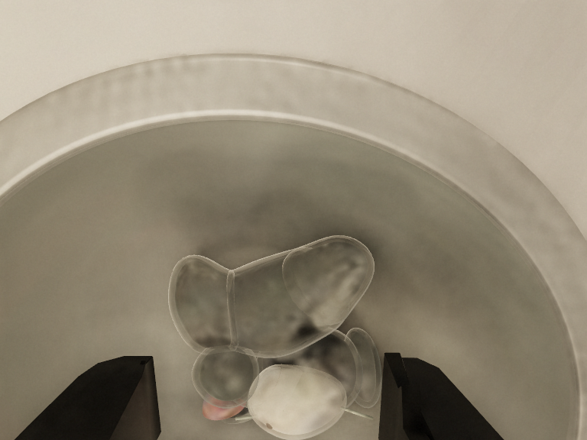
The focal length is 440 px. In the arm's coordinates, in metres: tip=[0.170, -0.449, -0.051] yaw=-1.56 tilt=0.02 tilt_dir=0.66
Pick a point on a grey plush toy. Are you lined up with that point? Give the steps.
Grey plush toy: at (257, 310)
Going straight down, the gripper lands at: (276, 351)
Gap right in the picture ≈ -0.005 m
Gap up in the picture ≈ 0.013 m
Picture right, in the arm's axes = (cos(yaw), sin(yaw)) = (cos(-1.56), sin(-1.56)) = (0.011, -1.000)
Picture up, in the arm's axes = (-sin(yaw), cos(yaw)) = (1.000, 0.011)
Move = gap right · picture right + gap up · picture up = -0.005 · (0.011, -1.000) + 0.013 · (1.000, 0.011) = (0.013, 0.005) m
New position = tip + move = (0.170, -0.449) + (0.013, 0.005) = (0.183, -0.444) m
Length of the move = √(0.013² + 0.005²) = 0.014 m
Lined up (within 0.02 m)? 0.014 < 0.02, so yes
